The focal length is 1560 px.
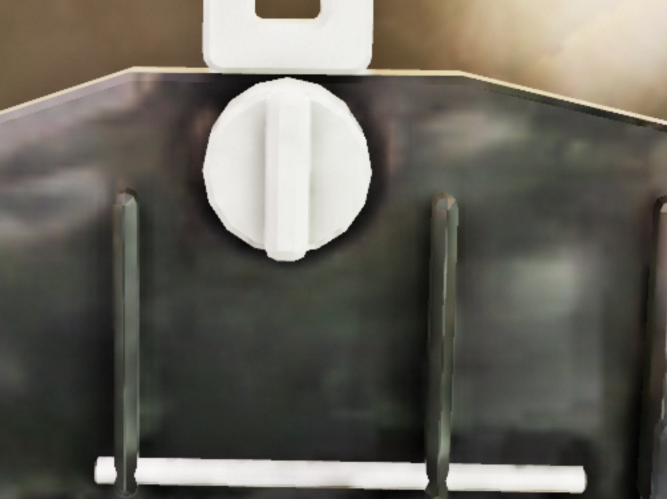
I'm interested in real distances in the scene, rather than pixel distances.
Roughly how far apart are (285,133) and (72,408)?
0.94 inches

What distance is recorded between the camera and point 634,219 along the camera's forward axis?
95 millimetres

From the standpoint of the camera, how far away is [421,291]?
96 mm

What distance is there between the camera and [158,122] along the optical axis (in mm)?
93

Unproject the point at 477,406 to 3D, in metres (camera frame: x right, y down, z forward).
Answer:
(0.009, 0.010, 0.098)

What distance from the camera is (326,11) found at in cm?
9.2

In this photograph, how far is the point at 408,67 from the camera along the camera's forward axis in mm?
149

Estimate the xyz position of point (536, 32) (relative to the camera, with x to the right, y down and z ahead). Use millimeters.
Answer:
(19, -20, 148)

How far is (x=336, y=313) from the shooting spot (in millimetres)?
96

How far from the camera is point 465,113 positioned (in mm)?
94

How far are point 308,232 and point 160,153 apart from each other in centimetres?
1.1

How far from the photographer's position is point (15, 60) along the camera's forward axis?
14.7 cm

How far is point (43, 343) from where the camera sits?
0.096 m

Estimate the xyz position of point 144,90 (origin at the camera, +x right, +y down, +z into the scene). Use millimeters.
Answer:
(-11, -9, 93)

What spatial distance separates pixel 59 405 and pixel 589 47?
7.2cm
